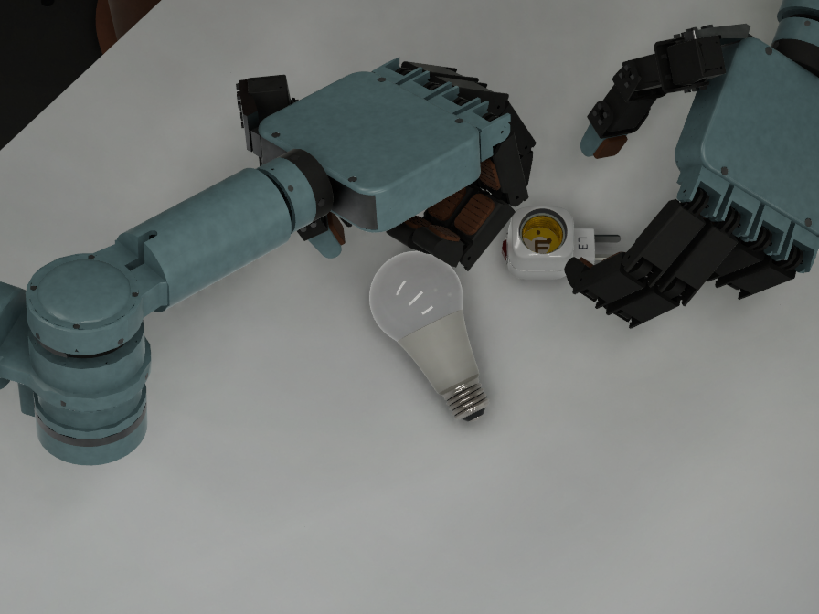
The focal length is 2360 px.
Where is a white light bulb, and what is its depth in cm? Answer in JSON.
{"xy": [409, 296], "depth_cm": 151.3}
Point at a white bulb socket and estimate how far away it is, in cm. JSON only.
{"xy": [535, 239], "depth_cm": 157.4}
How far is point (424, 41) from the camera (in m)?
1.640
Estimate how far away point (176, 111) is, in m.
1.623
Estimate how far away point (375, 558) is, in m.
1.517
